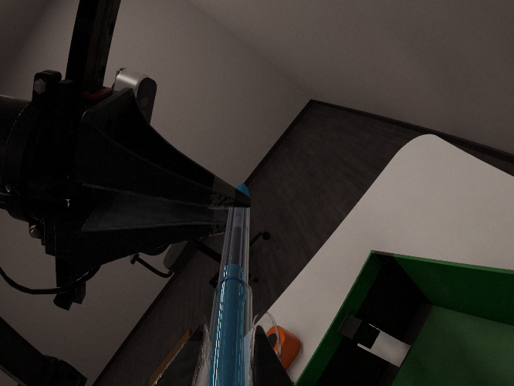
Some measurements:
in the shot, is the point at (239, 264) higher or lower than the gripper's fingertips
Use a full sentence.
The point at (239, 264) is higher in the shot.
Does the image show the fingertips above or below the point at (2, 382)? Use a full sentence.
In the image, the fingertips are above the point at (2, 382).
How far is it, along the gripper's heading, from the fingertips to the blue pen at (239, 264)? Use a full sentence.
The gripper's remaining advance to be level with the blue pen at (239, 264) is 3.1 centimetres.
